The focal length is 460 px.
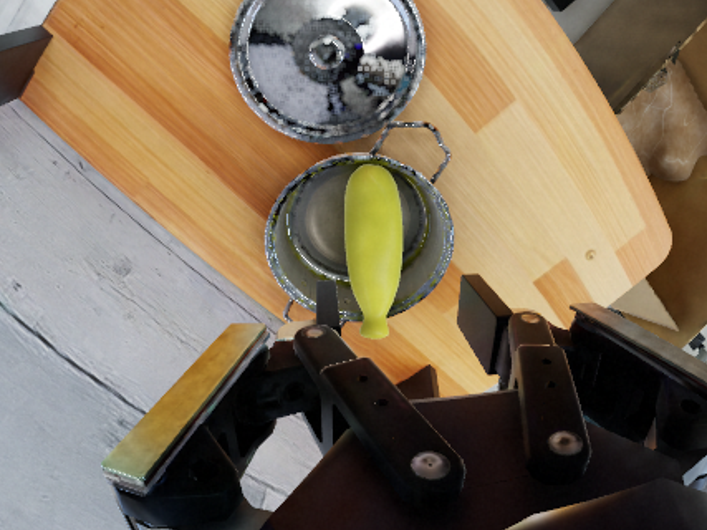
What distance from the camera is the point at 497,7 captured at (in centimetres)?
20.0

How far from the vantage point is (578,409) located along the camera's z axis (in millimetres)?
80

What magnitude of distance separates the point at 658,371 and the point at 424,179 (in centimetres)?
14.6

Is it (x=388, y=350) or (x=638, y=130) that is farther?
(x=638, y=130)

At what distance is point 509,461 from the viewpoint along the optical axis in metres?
0.076

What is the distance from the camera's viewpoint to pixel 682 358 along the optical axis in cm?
9.2

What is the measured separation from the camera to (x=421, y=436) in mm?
76

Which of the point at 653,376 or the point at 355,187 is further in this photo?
the point at 355,187

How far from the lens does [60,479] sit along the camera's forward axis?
12.9cm

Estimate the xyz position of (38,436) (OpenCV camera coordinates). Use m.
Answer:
(-0.114, 0.064, 0.132)

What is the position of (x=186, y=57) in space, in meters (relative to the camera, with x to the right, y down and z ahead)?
(-0.086, -0.108, 0.209)

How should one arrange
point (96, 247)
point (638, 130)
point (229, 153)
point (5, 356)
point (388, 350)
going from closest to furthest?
1. point (5, 356)
2. point (96, 247)
3. point (229, 153)
4. point (388, 350)
5. point (638, 130)

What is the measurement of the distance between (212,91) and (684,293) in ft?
2.616

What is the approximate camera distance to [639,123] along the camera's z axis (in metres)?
0.781

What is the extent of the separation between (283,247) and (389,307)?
0.069m

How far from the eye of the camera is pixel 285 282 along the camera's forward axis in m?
0.249

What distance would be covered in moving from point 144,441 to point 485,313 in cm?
10.6
